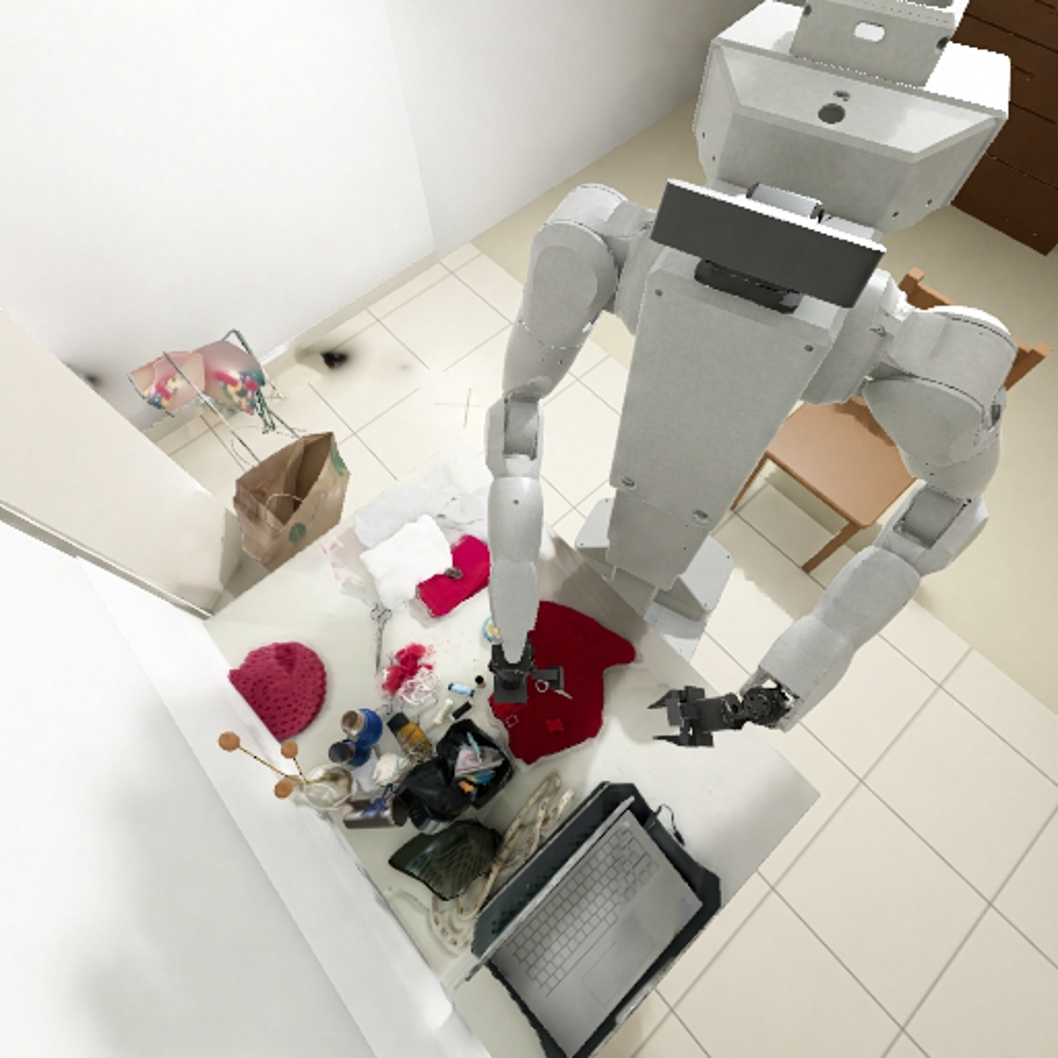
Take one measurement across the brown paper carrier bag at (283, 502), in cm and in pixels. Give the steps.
Actual size ≈ 27.7 cm
Edge pixels: (233, 508), (344, 497)
Apparent size = √((344 - 233)² + (508 - 497)²) = 112 px
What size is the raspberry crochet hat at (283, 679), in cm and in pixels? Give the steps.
Actual size ≈ 21.5 cm
Edge pixels: (258, 648), (314, 718)
Apparent size = √((314 - 258)² + (718 - 648)²) = 90 px
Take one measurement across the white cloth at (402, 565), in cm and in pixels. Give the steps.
Actual size ≈ 19.2 cm
Edge pixels: (376, 583), (444, 538)
Apparent size = √((444 - 376)² + (583 - 538)²) = 82 px
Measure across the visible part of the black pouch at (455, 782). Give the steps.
Actual size ≈ 14.0 cm
Edge pixels: (431, 758), (481, 808)
Apparent size = √((481 - 431)² + (808 - 758)²) = 71 px
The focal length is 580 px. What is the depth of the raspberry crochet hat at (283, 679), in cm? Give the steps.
Distance from the camera = focal length × actual size / apparent size = 580 × 21.5 / 90 = 138.6 cm
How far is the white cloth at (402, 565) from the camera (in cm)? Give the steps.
Distance from the camera = focal length × actual size / apparent size = 580 × 19.2 / 82 = 135.8 cm
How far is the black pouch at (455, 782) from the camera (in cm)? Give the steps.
Distance from the camera = focal length × actual size / apparent size = 580 × 14.0 / 71 = 114.4 cm
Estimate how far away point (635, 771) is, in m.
1.236
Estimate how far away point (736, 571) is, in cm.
220.2
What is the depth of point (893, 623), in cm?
210.2
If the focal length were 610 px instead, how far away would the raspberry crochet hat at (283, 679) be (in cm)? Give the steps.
Distance from the camera = focal length × actual size / apparent size = 610 × 21.5 / 90 = 145.7 cm
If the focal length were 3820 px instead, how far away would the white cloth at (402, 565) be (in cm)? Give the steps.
Distance from the camera = focal length × actual size / apparent size = 3820 × 19.2 / 82 = 894.4 cm
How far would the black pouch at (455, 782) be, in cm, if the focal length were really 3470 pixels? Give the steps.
Distance from the camera = focal length × actual size / apparent size = 3470 × 14.0 / 71 = 684.2 cm
